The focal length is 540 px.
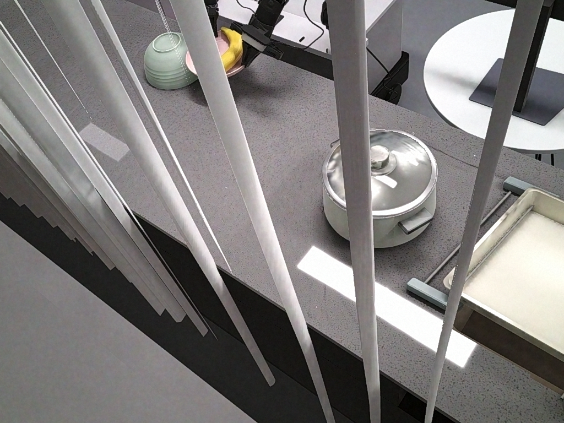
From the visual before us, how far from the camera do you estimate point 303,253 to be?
1182mm

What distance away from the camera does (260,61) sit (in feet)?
5.142

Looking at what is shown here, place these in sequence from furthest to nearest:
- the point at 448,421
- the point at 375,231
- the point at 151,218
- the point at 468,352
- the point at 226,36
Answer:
the point at 226,36 → the point at 151,218 → the point at 448,421 → the point at 375,231 → the point at 468,352

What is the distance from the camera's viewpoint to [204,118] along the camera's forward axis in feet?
4.824

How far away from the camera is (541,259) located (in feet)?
3.568

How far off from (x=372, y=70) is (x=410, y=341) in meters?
1.394

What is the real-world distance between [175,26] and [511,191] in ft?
3.762

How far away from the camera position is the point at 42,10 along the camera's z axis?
1903 millimetres

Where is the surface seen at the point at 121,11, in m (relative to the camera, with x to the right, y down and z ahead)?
(-0.544, -0.677, 1.821)

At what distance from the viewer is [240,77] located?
1542 mm

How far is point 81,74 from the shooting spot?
5.462 ft

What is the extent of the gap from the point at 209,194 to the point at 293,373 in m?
0.696

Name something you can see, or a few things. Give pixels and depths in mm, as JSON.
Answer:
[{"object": "pot", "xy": [403, 223], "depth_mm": 1061}]

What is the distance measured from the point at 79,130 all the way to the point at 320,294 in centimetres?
87.0

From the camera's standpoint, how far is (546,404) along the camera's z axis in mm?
938

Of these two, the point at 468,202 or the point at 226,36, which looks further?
the point at 226,36

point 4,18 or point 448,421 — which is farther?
point 4,18

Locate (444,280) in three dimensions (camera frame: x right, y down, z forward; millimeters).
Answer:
(312, 133, 1033)
